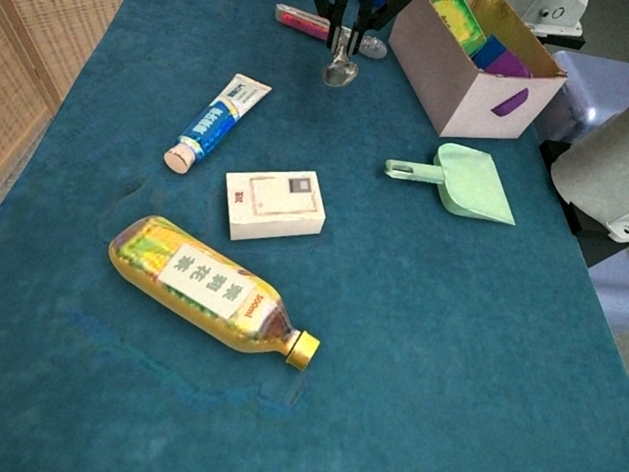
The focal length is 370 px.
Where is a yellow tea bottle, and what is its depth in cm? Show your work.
Location: (227, 293)
Edge pixels: (119, 233), (294, 344)
Apparent size = sqrt((294 - 119)**2 + (344 - 233)**2) = 207 px
Real size ~ 19.0 cm
Depth = focal length * real size / apparent size = 370 * 19.0 / 207 = 34.0 cm
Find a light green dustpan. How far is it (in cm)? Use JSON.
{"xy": [472, 183], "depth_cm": 53.9}
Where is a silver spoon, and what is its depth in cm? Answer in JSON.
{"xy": [345, 73], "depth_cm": 46.0}
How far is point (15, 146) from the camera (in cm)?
122.3
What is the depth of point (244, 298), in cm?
32.9
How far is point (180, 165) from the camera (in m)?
0.45
